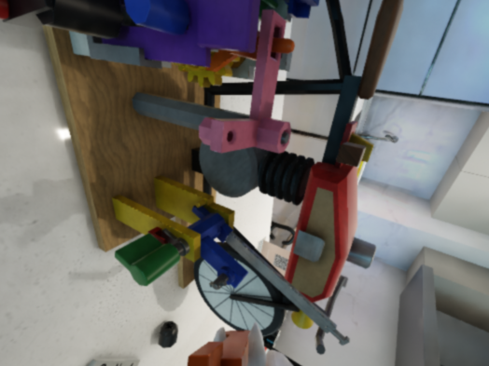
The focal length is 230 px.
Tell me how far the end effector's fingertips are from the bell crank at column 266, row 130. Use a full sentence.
From the end effector fingertips to the bell crank at column 266, row 130 it is 5.2 in.
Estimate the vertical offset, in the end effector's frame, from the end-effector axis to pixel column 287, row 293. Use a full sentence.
The gripper's vertical error to pixel column 287, row 293, expressed in its own frame, is 1.4 in down.
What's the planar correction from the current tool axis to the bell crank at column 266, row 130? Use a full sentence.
The in-plane displacement from the gripper axis to the bell crank at column 266, row 130 amounts to 0.4 in to the right and 4.1 in up.
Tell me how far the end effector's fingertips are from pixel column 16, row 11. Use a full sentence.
From the end effector fingertips to pixel column 16, row 11 it is 7.3 in.
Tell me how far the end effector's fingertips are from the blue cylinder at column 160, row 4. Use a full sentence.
From the end effector fingertips to the blue cylinder at column 160, row 4 it is 5.7 in.
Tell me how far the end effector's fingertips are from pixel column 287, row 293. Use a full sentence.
From the end effector fingertips to pixel column 287, row 293 it is 5.3 in.
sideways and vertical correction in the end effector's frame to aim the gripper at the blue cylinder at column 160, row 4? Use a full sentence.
In the end effector's frame, pointing the fingers straight at the blue cylinder at column 160, row 4 calls for a shift of 1.3 in to the left and 5.5 in up.
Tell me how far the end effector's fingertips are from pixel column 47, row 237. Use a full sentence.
From the end effector fingertips to pixel column 47, row 237 it is 8.5 in.
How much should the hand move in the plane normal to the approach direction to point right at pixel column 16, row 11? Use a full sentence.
To line the gripper up with pixel column 16, row 11 in its own frame, it should move 4.2 in to the left and 5.9 in up.
